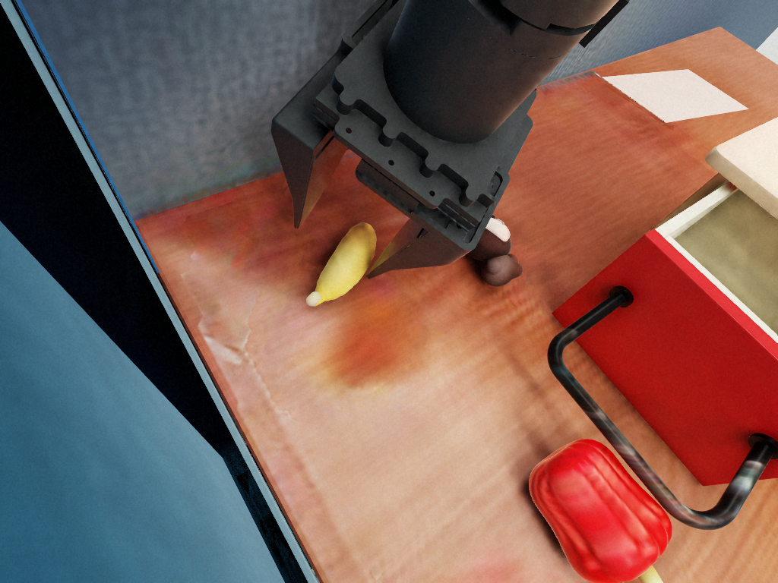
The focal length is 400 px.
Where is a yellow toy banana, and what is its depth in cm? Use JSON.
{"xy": [338, 266], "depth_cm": 23.2}
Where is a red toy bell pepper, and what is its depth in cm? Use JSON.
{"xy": [597, 486], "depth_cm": 18.1}
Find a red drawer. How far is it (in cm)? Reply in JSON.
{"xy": [717, 389], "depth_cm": 20.1}
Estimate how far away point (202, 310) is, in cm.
22.4
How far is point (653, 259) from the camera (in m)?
0.200
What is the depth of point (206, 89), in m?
0.211
